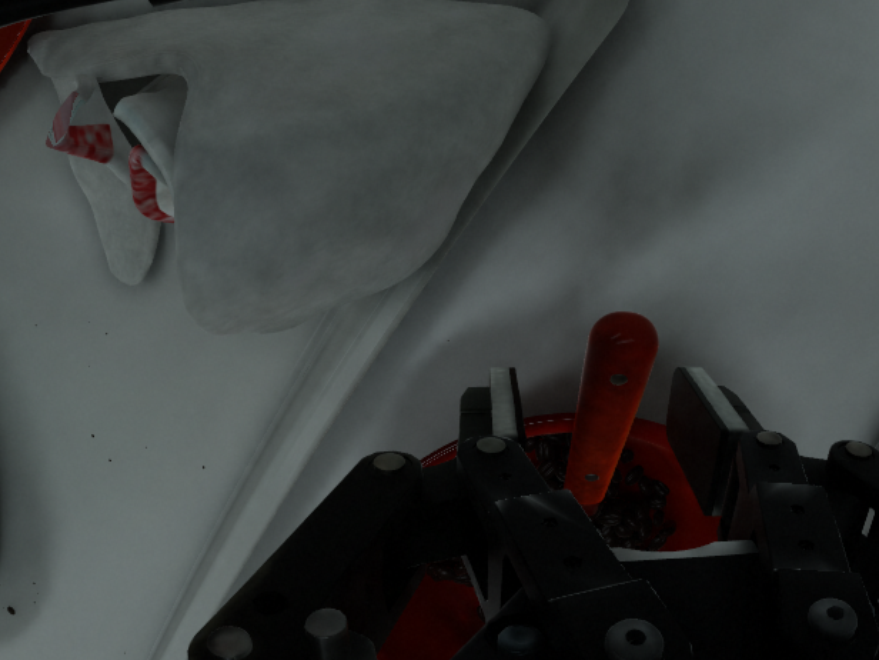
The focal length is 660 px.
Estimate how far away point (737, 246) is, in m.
0.245
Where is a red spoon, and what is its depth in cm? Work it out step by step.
Pixel: (611, 403)
Edge pixels: (576, 404), (633, 420)
Apparent size = sqrt((633 - 576)**2 + (420 - 404)**2) = 59 px
Real size ~ 1.7 cm
Distance from the camera = focal length * real size / apparent size = 660 * 1.7 / 59 = 19.0 cm
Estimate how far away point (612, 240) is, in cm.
24.3
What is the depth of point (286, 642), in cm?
7.5
